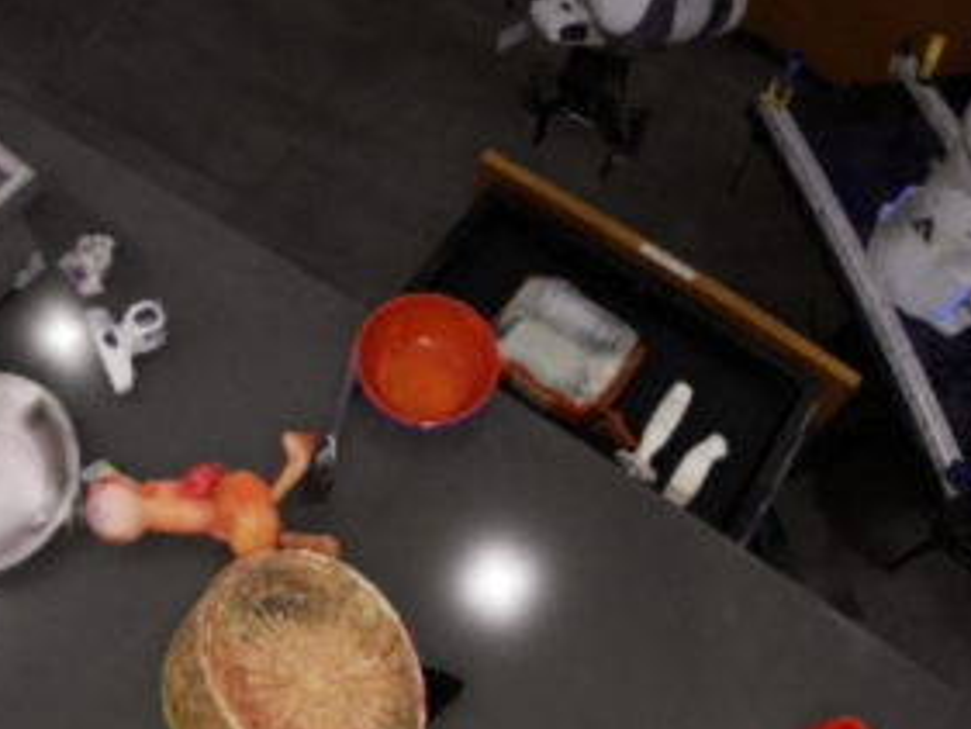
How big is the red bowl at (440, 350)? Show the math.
Physical span ≈ 14.0 cm
Edges: (355, 359), (500, 359)
Apparent span = 500 − 355 = 145 px
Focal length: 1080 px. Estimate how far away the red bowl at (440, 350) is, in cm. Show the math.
Depth = focal length × physical span ÷ apparent span = 1080 × 14.0 ÷ 145 = 104.3 cm
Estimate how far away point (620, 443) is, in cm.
116.0
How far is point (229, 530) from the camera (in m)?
0.950
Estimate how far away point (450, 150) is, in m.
2.272
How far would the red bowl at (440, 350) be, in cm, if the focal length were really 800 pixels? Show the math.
Depth = focal length × physical span ÷ apparent span = 800 × 14.0 ÷ 145 = 77.2 cm
